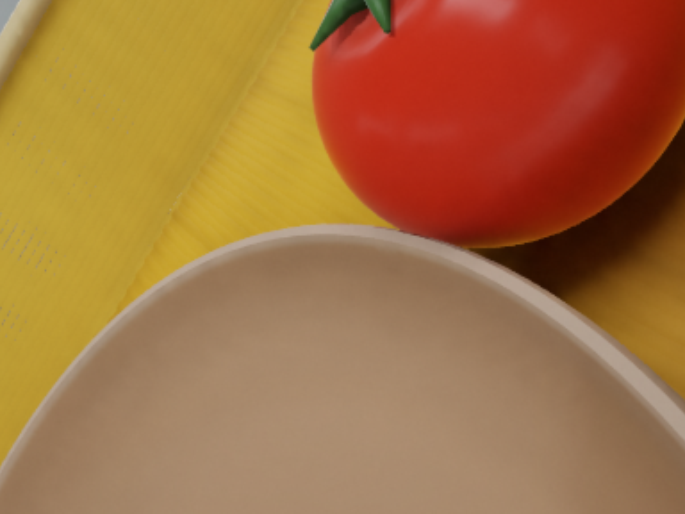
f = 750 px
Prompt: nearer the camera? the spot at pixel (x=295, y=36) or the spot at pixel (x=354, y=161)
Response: Going with the spot at pixel (x=354, y=161).

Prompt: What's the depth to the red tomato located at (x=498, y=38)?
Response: 9.2 cm, roughly.

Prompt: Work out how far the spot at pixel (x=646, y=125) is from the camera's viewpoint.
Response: Close to 9.8 cm.

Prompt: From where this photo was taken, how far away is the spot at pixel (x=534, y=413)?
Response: About 11.2 cm.

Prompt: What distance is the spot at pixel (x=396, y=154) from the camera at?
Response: 10.3 cm from the camera.

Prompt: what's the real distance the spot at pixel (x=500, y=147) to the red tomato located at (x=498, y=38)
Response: It's about 1.3 cm.

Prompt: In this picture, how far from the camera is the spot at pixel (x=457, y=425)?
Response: Roughly 12.4 cm.

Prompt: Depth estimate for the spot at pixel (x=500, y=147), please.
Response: That's 9.6 cm.

